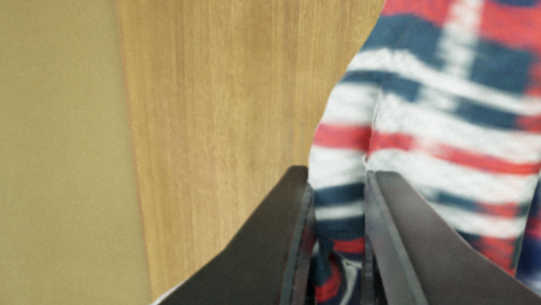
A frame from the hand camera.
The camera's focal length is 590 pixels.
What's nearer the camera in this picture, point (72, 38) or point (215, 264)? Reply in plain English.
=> Point (215, 264), by the look of it.
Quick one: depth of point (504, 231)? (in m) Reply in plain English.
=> It's roughly 0.082 metres from the lens.
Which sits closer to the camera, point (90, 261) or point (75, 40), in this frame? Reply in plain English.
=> Point (75, 40), I think.
